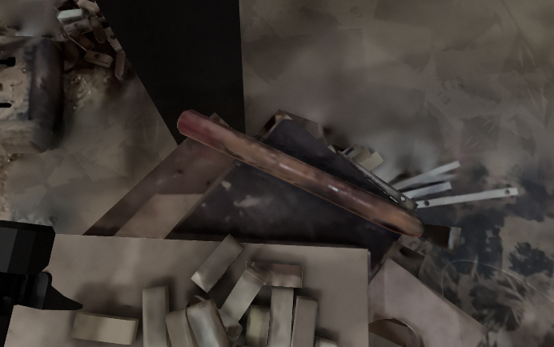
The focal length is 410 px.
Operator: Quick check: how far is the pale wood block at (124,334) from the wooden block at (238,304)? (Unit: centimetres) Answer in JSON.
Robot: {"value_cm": 11.9}
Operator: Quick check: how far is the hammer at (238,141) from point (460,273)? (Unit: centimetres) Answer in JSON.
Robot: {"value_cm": 71.5}
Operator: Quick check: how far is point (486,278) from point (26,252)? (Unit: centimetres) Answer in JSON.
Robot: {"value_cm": 93.8}
